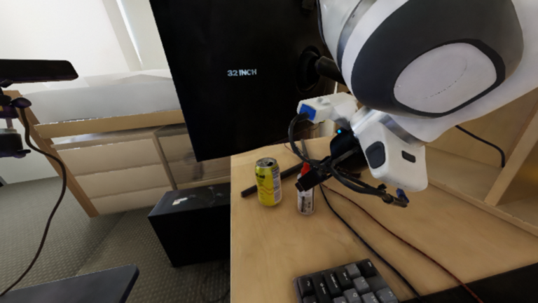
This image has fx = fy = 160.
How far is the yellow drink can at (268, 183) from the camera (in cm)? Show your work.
True size: about 12.9 cm
Edges: (265, 157), (272, 205)
Size in pixels = sqrt((272 - 265)^2 + (205 - 157)^2) = 49 px
Distance from the camera = focal length * true size / size in pixels = 160 * 12.9 / 49 = 42.1 cm
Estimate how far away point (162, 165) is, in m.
1.479
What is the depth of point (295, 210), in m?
0.413
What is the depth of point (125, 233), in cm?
134.7
